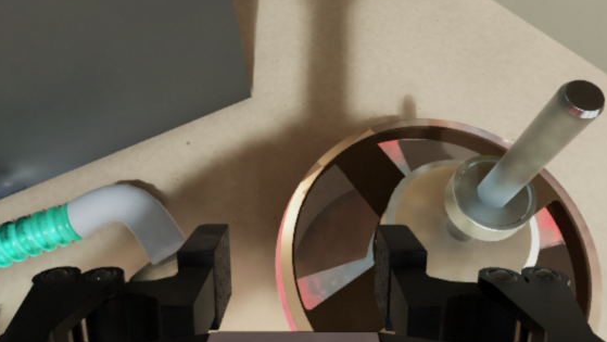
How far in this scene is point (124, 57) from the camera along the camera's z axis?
245mm

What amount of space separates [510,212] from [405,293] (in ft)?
0.234

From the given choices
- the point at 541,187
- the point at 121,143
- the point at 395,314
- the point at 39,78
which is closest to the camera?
the point at 395,314

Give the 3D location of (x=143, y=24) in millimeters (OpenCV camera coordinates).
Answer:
(-82, -76, 234)

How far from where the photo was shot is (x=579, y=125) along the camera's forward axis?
0.308 ft

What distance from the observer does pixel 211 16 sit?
25.0cm

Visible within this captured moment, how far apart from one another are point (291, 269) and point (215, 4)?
150 millimetres

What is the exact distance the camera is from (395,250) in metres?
0.089

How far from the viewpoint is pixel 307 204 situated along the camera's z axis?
0.255 meters

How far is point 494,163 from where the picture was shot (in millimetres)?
141

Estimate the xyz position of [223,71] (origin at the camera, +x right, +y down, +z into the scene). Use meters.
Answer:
(-0.052, -0.064, 0.290)

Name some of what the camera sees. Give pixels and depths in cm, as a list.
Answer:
- spoked wheel (494, 201): 13.1 cm
- green ribbed hose (85, 212): 26.1 cm

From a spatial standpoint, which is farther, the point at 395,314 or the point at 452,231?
the point at 452,231

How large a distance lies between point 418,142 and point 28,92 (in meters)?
0.212

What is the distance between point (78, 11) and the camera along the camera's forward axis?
21.2 centimetres

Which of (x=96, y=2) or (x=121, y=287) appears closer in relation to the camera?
(x=121, y=287)

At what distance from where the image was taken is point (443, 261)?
6.19 inches

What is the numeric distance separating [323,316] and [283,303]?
27 millimetres
